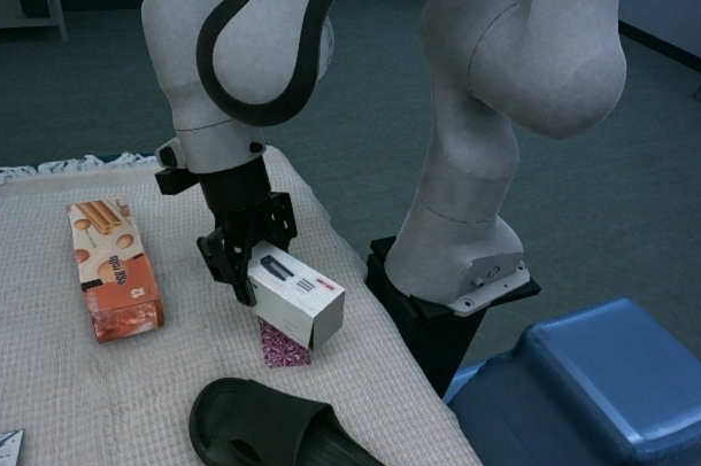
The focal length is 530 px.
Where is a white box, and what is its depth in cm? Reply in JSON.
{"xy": [297, 285], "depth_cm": 61.2}
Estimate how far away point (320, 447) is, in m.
0.581
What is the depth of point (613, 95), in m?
0.499
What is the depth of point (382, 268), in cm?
82.2
